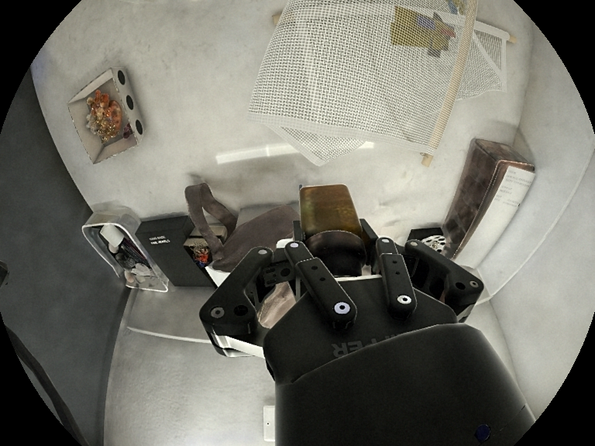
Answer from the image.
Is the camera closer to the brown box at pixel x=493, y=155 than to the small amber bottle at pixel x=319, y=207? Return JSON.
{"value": false}
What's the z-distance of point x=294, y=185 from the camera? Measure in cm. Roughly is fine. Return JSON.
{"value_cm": 29}
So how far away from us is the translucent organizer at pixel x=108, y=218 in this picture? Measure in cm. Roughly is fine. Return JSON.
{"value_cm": 28}
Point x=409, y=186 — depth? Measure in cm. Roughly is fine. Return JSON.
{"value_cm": 30}
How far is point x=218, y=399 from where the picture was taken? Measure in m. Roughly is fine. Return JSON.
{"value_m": 0.27}
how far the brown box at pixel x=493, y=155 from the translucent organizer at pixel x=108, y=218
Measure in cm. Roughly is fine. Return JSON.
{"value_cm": 62}
